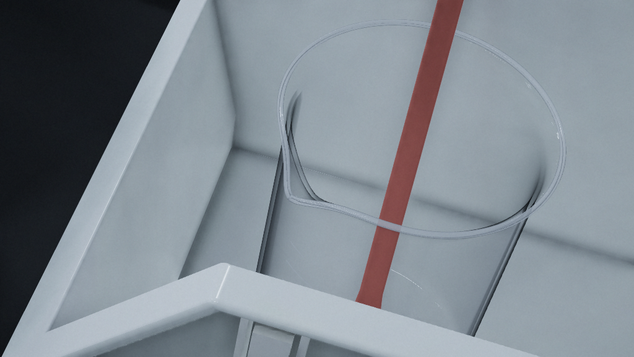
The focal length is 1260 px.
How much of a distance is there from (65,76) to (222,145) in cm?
7.0

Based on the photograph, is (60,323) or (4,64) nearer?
(60,323)

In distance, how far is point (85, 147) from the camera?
1.345ft

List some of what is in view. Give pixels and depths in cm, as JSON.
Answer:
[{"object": "red stirring stick", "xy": [416, 126], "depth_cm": 32.8}]

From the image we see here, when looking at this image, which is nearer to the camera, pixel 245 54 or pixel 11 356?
pixel 11 356

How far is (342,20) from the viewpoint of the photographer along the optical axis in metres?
0.367

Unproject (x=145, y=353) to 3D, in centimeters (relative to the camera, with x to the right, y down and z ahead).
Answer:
(-3.8, 3.9, 28.2)

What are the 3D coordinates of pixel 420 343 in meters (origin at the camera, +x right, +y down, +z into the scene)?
(0.020, 0.032, 0.246)

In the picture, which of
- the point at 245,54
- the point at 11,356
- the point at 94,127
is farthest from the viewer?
the point at 94,127

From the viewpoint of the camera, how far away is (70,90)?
42.5 centimetres

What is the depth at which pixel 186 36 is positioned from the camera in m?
0.358

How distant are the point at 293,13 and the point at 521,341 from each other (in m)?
0.120

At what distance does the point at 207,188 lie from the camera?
38.7 centimetres

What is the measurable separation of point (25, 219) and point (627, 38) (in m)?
0.187

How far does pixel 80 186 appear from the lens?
399 mm

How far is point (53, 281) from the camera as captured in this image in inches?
11.97

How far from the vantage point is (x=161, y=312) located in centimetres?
25.5

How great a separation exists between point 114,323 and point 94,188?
0.225ft
